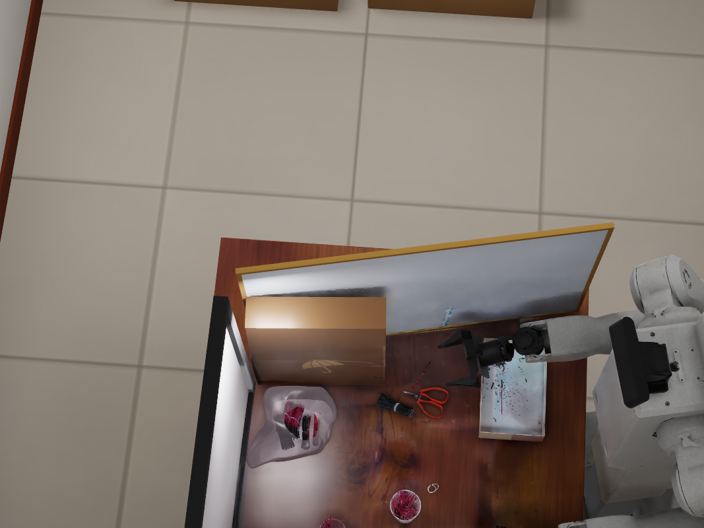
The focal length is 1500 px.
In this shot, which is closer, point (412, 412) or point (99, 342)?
point (412, 412)

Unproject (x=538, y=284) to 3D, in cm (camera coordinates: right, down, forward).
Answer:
(44.4, 4.8, 358.3)

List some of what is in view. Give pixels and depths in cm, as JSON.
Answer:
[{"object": "brown cardboard box", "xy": [356, 334], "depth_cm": 339.9}]

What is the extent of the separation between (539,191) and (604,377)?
1.585 meters

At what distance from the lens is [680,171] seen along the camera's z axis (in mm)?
4797

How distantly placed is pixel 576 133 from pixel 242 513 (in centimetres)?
185.8

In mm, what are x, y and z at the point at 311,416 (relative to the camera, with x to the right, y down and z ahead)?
(-102, 379, 3737)

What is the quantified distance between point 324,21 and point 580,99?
0.890 metres

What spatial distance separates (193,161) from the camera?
483.5 centimetres

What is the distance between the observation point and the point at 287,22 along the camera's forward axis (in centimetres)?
501.5

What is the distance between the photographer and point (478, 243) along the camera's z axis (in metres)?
3.262

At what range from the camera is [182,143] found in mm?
4859

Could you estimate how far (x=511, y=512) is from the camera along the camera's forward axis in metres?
3.652

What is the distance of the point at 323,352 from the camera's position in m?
3.535

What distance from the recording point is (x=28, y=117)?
4901 mm

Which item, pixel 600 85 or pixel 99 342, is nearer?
pixel 99 342

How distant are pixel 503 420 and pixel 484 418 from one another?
4.6 centimetres
